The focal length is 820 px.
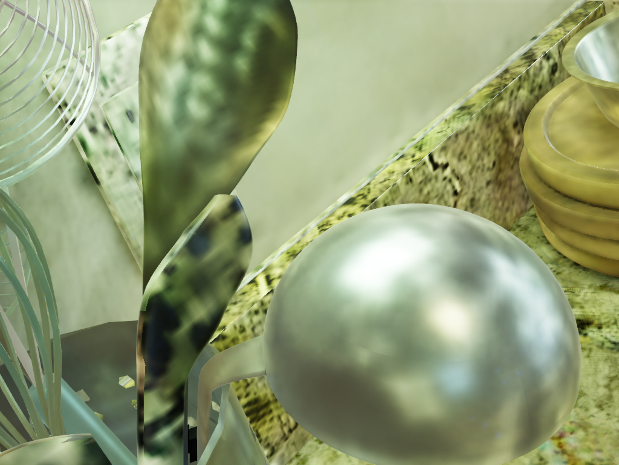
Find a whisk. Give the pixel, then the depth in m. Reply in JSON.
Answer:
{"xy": [54, 412], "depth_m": 0.216}

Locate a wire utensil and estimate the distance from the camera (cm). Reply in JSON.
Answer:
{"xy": [5, 185], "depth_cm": 27.4}

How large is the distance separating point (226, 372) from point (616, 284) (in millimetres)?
347

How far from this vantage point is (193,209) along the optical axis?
0.258m

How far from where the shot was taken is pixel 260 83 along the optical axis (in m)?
0.269

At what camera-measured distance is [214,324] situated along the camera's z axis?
0.243m

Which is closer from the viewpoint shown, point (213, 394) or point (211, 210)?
point (211, 210)

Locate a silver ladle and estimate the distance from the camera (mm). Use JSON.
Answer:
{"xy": [486, 321], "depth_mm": 193}

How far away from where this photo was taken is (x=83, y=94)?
29.8 cm

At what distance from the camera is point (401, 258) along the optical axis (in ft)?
0.659

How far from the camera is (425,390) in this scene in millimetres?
189

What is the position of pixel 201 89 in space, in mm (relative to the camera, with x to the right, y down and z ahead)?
(-35, -46, 261)

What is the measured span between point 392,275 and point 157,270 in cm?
7.4

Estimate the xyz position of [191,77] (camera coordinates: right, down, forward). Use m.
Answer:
(-0.037, -0.049, 0.258)

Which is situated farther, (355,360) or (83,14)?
(83,14)

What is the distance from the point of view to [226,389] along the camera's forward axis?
245 mm

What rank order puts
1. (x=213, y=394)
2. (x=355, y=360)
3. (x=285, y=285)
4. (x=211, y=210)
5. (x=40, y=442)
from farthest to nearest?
(x=213, y=394) > (x=211, y=210) > (x=285, y=285) > (x=355, y=360) > (x=40, y=442)

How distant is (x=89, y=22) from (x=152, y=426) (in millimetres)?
160

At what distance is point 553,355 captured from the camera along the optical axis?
0.200 m

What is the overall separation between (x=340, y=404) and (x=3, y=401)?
0.160 m

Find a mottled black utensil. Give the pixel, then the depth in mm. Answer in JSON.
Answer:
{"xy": [203, 258], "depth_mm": 241}
